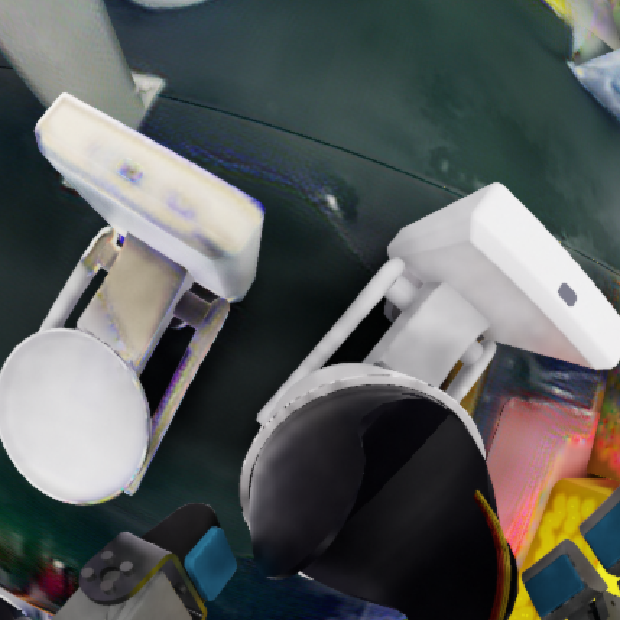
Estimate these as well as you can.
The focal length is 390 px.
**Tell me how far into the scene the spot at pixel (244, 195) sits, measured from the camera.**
roughly 0.121 m

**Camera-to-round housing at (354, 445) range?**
roughly 0.111 m

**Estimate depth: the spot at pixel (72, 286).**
roughly 0.201 m

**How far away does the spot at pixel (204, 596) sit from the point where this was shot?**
roughly 0.095 m

